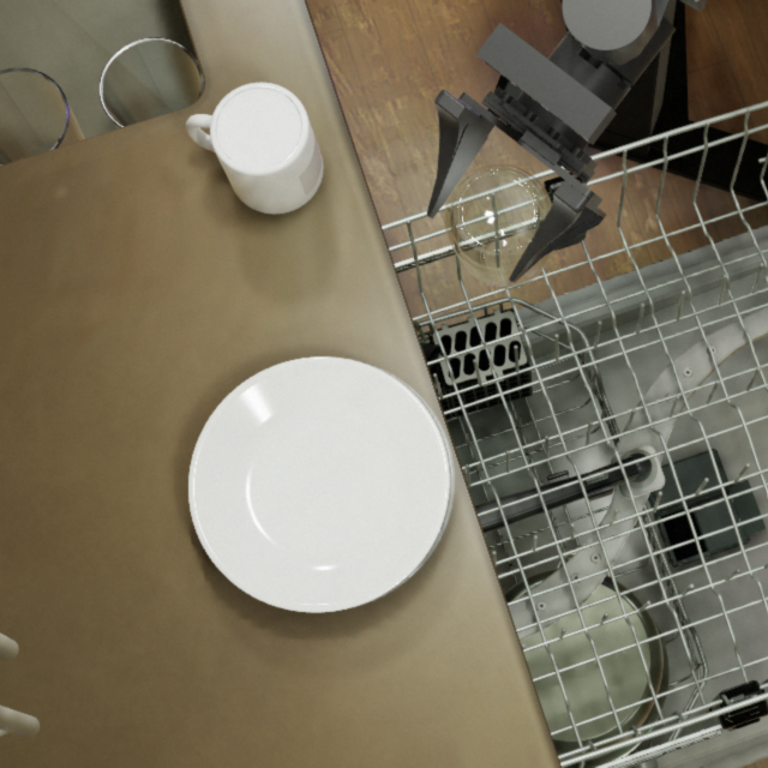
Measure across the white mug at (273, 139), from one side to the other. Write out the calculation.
Real span: about 8.4 cm
Edge pixels: (227, 176), (307, 113)
Span in pixels = sqrt((307 - 227)^2 + (176 - 113)^2) = 102 px
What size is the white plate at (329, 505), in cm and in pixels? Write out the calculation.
Real span: about 20.4 cm
Edge pixels: (188, 484), (450, 484)
Span in pixels = 450 - 188 = 262 px
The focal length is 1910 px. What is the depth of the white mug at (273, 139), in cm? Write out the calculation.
Distance = focal length * real span / span in pixels = 1910 * 8.4 / 102 = 157.3 cm
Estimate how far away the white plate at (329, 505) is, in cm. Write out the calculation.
Distance = focal length * real span / span in pixels = 1910 * 20.4 / 262 = 148.7 cm
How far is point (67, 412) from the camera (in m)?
1.55
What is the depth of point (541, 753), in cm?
148.6
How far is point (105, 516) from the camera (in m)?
1.53
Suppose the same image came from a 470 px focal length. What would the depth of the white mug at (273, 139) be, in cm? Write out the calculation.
Distance = focal length * real span / span in pixels = 470 * 8.4 / 102 = 38.7 cm
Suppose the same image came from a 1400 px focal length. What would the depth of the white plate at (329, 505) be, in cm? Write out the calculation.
Distance = focal length * real span / span in pixels = 1400 * 20.4 / 262 = 109.0 cm
